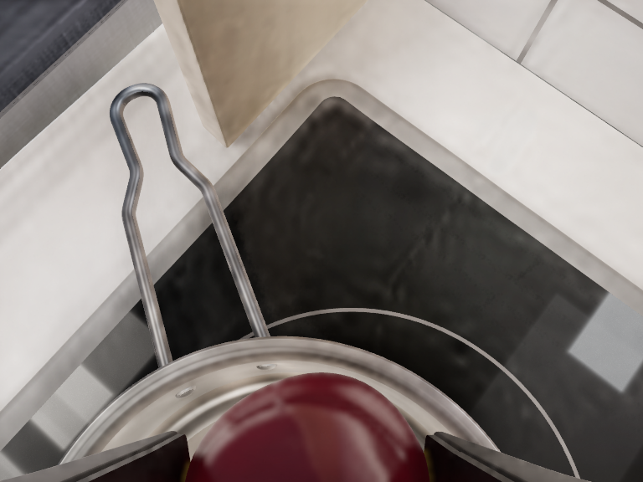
- From the camera, how far is the spot at pixel (531, 387)?
[a] 7.8cm
[b] 15.3cm
- [b]
- Which is more close to camera, the spot at pixel (234, 380) or the spot at pixel (566, 207)?
[a] the spot at pixel (234, 380)
[b] the spot at pixel (566, 207)
- [a]
- So how much further back is the spot at pixel (484, 422) than the spot at pixel (219, 475), then?
[a] 7.1cm
[b] 1.9cm
[c] 3.7cm
[d] 1.0cm
- [a]
- What distance is the spot at pixel (375, 408) from the camera at?
[a] 9.3cm
[b] 3.3cm
[c] 5.6cm
[d] 2.0cm
- [a]
- Range to the spot at pixel (506, 110)?
[a] 7.8cm
[b] 27.2cm
[c] 11.8cm
[d] 17.9cm
- [d]
- How far is the spot at pixel (531, 387) from the spot at pixel (234, 380)?
[a] 12.8cm
[b] 7.1cm
[c] 23.0cm
- [b]
